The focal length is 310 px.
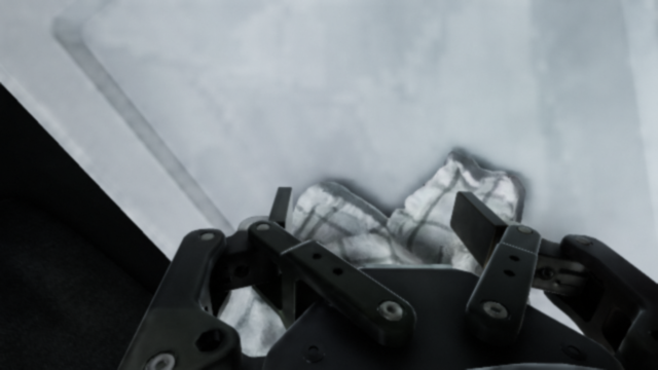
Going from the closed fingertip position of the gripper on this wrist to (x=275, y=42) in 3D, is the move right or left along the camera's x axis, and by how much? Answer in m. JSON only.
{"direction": "left", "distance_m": 0.056}

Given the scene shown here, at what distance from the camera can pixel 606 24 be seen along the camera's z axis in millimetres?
181

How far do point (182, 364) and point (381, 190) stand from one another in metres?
0.191

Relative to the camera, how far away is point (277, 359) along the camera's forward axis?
0.067 metres

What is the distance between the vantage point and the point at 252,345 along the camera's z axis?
17.1 cm

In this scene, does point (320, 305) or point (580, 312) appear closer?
point (320, 305)

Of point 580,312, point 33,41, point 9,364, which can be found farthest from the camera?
point 9,364

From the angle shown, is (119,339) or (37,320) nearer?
(37,320)

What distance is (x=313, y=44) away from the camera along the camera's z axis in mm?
192

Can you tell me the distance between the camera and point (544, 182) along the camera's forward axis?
231 millimetres

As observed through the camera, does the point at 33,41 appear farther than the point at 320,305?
Yes

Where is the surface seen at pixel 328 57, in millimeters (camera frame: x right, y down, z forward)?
(0, -82, 196)

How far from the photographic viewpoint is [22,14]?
0.171m

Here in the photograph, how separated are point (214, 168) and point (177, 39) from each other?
84mm

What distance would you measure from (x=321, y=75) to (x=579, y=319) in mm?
178

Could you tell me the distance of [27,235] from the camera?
0.321 m

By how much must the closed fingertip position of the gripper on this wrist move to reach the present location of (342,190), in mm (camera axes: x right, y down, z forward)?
(-12, -2, 52)

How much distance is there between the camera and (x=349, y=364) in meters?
0.066

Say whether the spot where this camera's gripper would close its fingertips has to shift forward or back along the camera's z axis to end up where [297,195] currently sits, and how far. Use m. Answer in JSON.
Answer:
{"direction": "forward", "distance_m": 0.062}

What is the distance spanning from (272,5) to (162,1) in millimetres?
63

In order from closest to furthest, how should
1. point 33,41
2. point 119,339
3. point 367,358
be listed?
point 367,358
point 33,41
point 119,339

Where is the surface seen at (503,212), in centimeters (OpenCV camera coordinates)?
(12.6, 2.0, 22.1)

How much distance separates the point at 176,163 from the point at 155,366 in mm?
174

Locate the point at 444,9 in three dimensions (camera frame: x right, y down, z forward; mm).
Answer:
(70, -106, 186)

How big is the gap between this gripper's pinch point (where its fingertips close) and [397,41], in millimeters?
101

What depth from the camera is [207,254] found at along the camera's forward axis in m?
0.096

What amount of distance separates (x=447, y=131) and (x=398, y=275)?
6.08 inches
